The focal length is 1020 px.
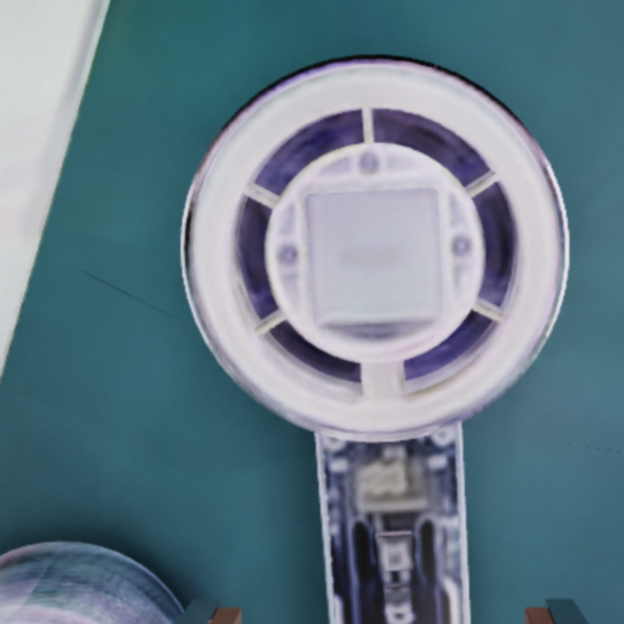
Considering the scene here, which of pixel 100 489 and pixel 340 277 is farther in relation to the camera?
pixel 100 489

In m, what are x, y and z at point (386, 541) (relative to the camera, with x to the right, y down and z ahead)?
(0.013, 0.039, 0.173)

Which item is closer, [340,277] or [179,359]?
[340,277]

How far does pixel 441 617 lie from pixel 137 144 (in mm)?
111

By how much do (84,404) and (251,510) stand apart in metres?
0.041

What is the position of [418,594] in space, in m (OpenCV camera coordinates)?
(0.019, 0.050, 0.177)

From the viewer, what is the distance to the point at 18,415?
0.218 meters

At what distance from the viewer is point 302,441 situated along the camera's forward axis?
0.213 metres

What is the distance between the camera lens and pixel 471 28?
0.675 ft

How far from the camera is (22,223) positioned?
21.4 cm

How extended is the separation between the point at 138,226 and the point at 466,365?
0.087 metres

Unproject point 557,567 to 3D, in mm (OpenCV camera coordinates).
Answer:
(52, 54, 210)

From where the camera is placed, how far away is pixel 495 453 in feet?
0.688

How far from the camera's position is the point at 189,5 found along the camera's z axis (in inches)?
8.29

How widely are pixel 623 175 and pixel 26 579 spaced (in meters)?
0.142

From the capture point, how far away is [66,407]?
217 mm

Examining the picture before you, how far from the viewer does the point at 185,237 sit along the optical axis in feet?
0.509

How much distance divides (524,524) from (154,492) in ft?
0.257

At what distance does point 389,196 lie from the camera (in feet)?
0.494

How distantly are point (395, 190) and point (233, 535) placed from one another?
96 mm
